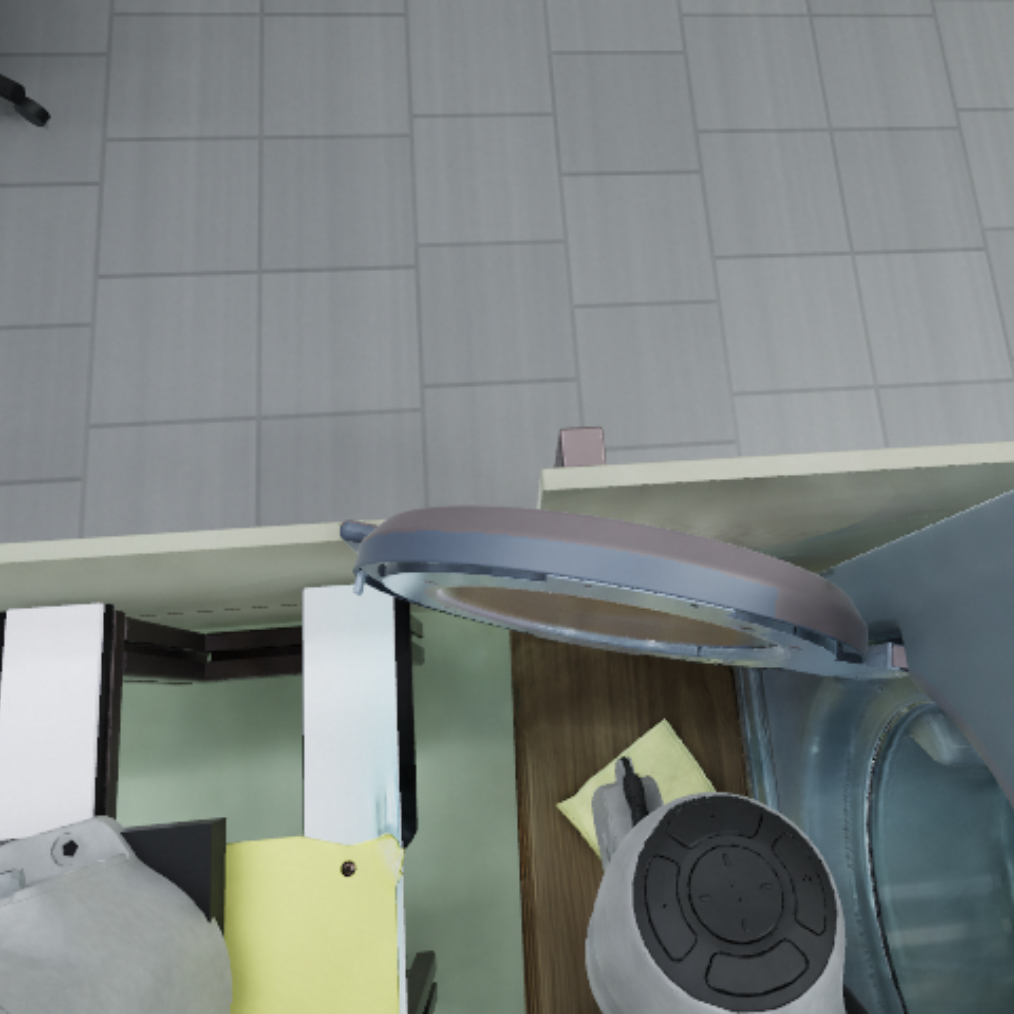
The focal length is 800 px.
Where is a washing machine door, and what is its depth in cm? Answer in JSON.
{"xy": [698, 603], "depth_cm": 28.5}
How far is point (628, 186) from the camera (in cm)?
170.3
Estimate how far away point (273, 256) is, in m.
1.593
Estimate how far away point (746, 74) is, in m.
1.798
